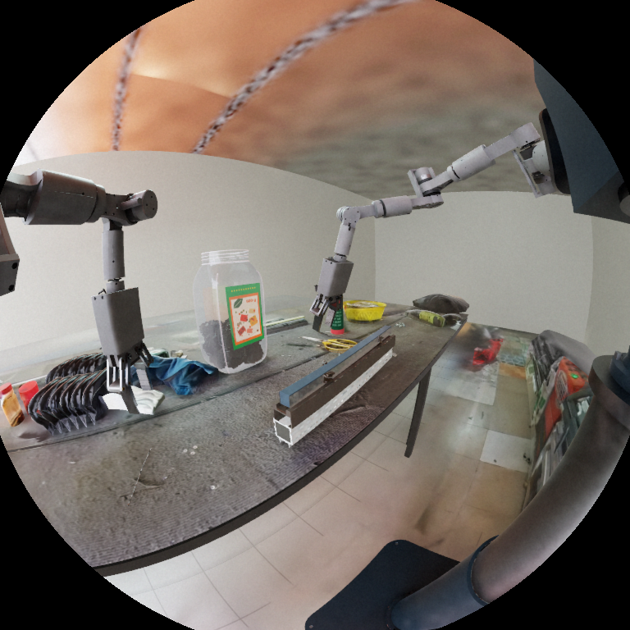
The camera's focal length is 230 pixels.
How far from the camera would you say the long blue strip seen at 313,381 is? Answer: approx. 304 mm
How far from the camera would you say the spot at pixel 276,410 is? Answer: approx. 288 mm
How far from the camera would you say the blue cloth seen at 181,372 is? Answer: approx. 435 mm
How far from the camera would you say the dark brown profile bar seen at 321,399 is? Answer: approx. 314 mm
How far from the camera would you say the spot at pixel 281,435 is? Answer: approx. 290 mm
